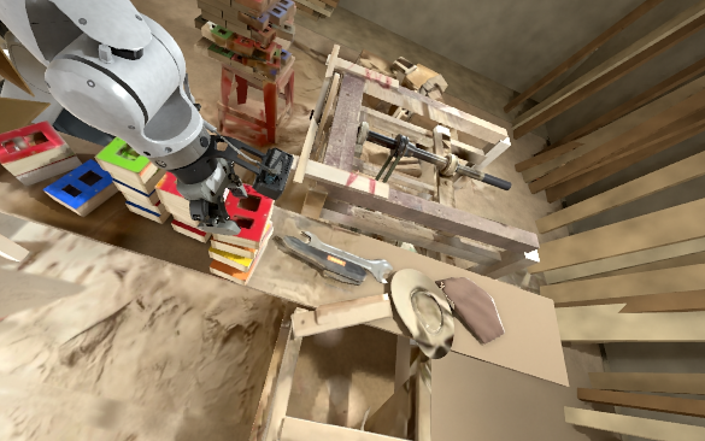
Can you estimate how far the hat @ 423,324 is from the spot at pixel 211,225 in cm? Leave out the unit. -> 58.2
Estimate depth: the yellow block @ 238,259. In cm, please. Leave out the unit. -> 53.4
Hey, which is nearer the camera, the black cylinder @ 399,146 or the blue wooden block @ 81,187? -> blue wooden block
Please tell me the depth of the red block @ 7,148 as seen from the camera. In cm, please. Leave out the unit. -> 58.5
For the spot at pixel 398,100 and the hat @ 423,324, whose distance to the camera is larger? -> spot at pixel 398,100
How far is the spot at pixel 465,117 from me, looking through this camera in cm? Leave out the unit. -> 122.8
What's the camera's distance to the spot at pixel 479,304 in cm? Leave out the unit. -> 81.0
